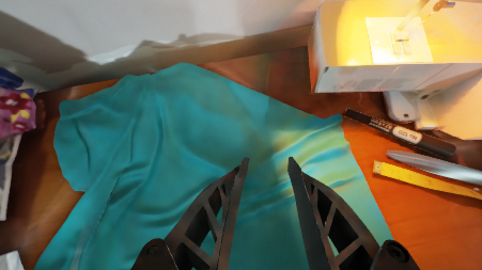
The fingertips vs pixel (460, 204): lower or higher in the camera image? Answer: In the camera image, the fingertips appear higher than pixel (460, 204).
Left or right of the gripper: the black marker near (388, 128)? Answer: For the black marker near (388, 128), it's right.
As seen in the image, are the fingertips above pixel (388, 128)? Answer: No.
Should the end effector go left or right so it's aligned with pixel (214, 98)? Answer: Going by the photo, left.
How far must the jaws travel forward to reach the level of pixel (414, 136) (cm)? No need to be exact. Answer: Still 10 centimetres.
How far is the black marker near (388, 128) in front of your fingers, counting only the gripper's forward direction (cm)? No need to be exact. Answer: The black marker near (388, 128) is 11 centimetres ahead.
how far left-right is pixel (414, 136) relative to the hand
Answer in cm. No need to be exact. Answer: My estimate is 20 centimetres right.
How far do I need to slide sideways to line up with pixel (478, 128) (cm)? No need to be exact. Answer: Maybe 24 centimetres right.
